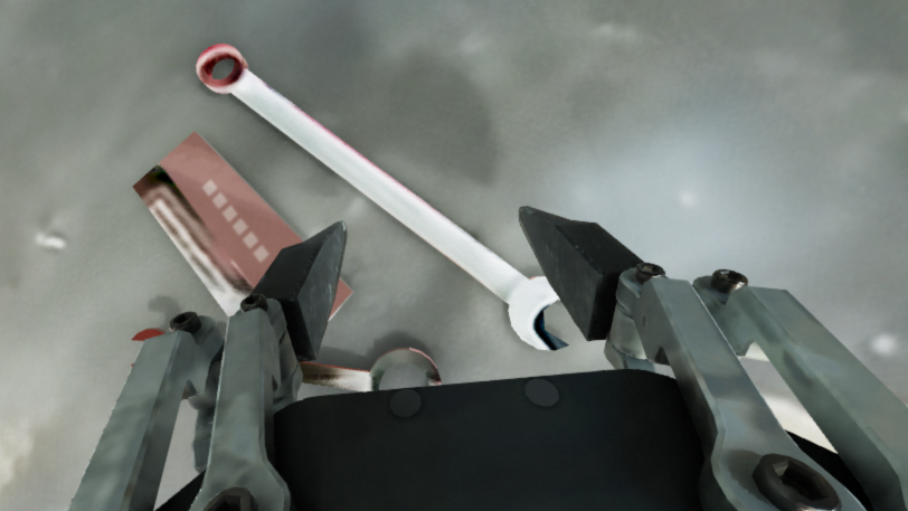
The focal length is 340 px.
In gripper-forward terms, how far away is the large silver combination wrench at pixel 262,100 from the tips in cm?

Approx. 4.9 cm.

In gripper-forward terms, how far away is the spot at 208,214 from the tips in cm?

Approx. 1.9 cm.

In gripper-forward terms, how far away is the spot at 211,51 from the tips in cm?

Approx. 6.4 cm.

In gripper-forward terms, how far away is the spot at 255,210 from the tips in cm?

Approx. 1.8 cm.

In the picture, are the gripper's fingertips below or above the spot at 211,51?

Below.

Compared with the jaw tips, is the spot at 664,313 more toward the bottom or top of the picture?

Bottom.

